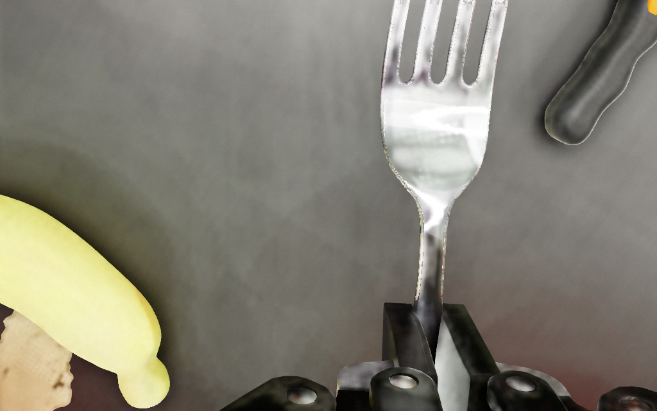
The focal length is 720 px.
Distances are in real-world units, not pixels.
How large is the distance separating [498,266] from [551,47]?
7.3cm

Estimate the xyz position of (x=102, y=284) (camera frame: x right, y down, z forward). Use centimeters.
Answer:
(-6.8, 2.4, 21.6)

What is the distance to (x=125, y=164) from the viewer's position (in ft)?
0.751

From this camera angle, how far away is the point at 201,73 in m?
0.221

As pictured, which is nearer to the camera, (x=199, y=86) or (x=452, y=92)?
(x=452, y=92)

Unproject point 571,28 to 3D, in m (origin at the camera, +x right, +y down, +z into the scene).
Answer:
(0.075, -0.054, 0.220)

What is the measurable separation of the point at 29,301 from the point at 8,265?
0.013 meters

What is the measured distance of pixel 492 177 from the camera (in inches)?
9.17

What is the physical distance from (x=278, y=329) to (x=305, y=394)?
0.417 feet

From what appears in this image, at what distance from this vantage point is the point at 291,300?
0.243 meters

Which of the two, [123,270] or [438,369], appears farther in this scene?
[123,270]

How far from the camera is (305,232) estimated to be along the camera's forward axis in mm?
237

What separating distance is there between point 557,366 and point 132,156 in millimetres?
163

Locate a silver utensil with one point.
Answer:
(435, 153)

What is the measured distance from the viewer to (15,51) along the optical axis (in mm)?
218

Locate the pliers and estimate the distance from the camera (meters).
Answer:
[605,61], 0.207 meters

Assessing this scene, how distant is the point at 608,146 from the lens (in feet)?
0.757

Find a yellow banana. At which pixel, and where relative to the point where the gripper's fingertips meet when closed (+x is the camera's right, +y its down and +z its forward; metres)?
[106, 307], offset (-0.089, -0.002, 0.041)

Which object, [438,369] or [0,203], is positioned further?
[0,203]

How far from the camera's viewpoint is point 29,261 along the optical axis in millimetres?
208
